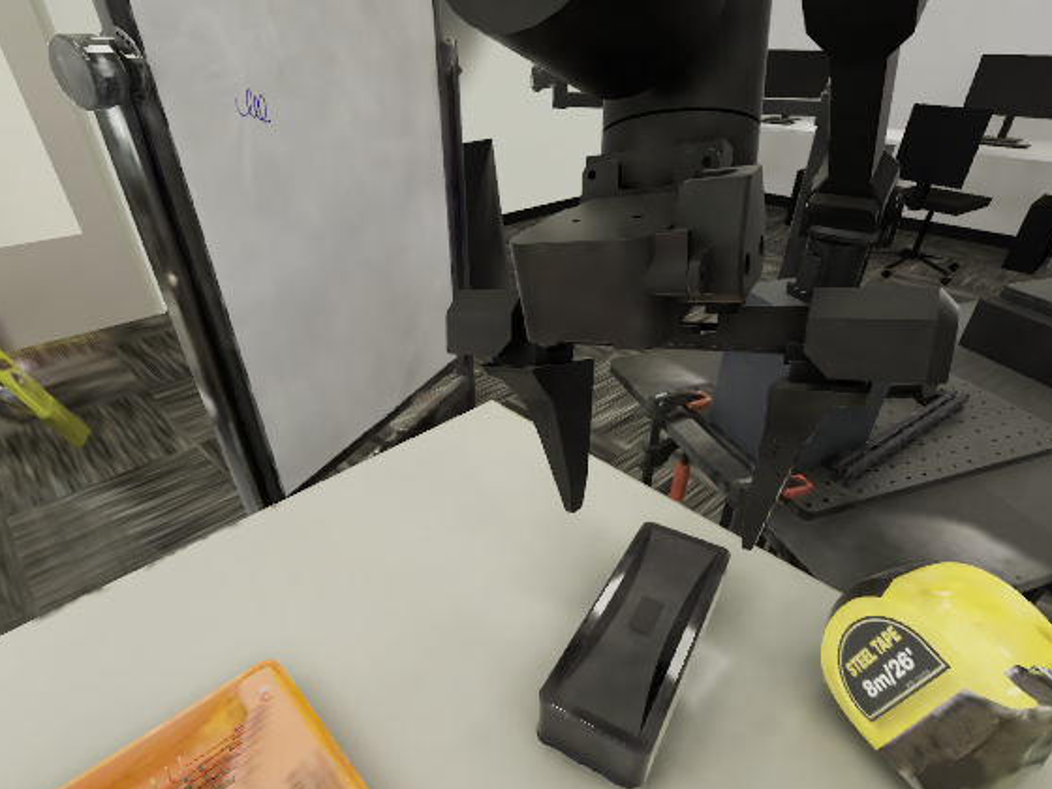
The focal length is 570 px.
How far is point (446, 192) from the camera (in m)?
1.123
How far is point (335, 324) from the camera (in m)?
0.931
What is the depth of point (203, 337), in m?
0.707
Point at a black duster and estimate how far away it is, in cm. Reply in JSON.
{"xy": [602, 667], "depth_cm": 24.0}
